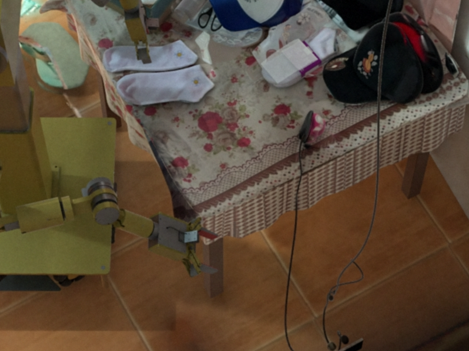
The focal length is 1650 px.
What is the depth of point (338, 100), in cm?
440.3
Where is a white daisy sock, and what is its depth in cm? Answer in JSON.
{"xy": [184, 87], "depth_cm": 445.1}
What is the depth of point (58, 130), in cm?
490.2
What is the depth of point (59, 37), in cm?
528.2
